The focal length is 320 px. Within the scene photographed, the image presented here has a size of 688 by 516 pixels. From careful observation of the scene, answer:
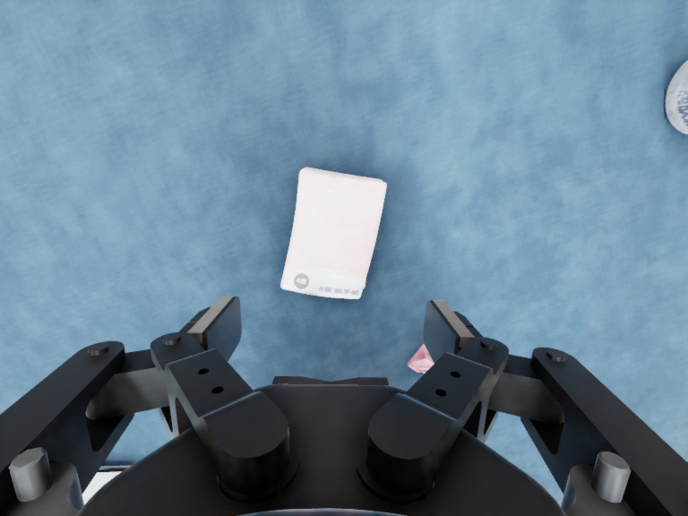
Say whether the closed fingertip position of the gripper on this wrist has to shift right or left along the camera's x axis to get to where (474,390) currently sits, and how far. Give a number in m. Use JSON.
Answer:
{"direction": "right", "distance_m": 0.035}

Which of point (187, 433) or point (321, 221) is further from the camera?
point (321, 221)

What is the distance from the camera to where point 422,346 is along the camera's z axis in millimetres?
240

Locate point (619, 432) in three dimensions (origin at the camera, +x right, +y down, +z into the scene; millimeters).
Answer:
(59, 37, 69)

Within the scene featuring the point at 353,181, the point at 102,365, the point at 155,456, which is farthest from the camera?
the point at 353,181

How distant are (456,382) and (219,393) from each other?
5.4cm

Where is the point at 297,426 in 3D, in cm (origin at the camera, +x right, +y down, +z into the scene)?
(-1.0, 3.6, 6.9)

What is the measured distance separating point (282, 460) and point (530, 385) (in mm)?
78

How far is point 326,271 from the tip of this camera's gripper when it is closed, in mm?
49

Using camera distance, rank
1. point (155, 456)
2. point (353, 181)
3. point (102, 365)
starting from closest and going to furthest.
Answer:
point (155, 456) < point (102, 365) < point (353, 181)

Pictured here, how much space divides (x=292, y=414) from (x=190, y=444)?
0.069 ft

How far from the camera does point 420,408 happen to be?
6.4 cm

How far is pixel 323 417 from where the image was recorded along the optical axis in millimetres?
72

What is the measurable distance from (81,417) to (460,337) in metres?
0.11

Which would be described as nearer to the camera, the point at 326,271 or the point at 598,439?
the point at 598,439

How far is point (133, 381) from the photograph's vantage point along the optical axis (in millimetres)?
94

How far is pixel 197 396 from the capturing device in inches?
2.71

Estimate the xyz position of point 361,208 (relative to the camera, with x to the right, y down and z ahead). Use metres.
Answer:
(0.010, -0.030, 0.190)

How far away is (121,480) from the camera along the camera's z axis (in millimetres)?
56

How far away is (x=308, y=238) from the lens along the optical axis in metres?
0.19

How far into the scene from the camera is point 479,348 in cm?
10.1

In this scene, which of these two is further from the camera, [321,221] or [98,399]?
[321,221]

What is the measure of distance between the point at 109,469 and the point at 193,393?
10.77 inches

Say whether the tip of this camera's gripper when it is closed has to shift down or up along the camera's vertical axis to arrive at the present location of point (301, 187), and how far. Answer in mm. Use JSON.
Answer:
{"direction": "up", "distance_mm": 67}

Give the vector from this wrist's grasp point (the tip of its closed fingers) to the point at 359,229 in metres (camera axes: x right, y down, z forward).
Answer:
(0.014, -0.043, 0.040)

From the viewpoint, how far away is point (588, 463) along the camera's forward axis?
0.07m

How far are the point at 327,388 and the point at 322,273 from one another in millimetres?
120
